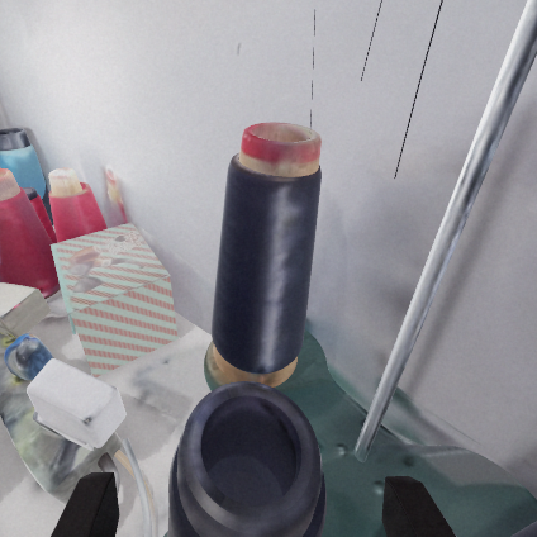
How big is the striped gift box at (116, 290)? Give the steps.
True span: about 15.9 cm
Edges: (100, 230), (136, 358)
Span in the image = sqrt((136 - 100)^2 + (358 - 230)^2) = 133 px
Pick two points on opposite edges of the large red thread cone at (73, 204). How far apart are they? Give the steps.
True span: about 8.7 cm
Edges: (63, 167), (82, 235)
Span in the image = sqrt((82 - 63)^2 + (235 - 167)^2) = 71 px
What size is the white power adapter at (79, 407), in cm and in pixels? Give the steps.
True span: about 7.3 cm
Edges: (29, 383), (118, 426)
Span in the image = sqrt((118 - 29)^2 + (426 - 383)^2) = 99 px
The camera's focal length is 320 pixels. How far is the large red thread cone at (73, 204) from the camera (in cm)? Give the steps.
Depth = focal length * true span / span in the image = 320 * 8.7 / 71 = 39.2 cm
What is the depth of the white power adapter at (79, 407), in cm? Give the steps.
Depth = focal length * true span / span in the image = 320 * 7.3 / 99 = 23.6 cm
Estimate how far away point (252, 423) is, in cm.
9.0
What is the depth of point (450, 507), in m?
0.171
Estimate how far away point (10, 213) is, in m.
0.380
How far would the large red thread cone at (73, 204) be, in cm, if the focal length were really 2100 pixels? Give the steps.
Depth = focal length * true span / span in the image = 2100 * 8.7 / 71 = 257.3 cm
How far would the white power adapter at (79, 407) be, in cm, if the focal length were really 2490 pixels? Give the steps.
Depth = focal length * true span / span in the image = 2490 * 7.3 / 99 = 183.6 cm
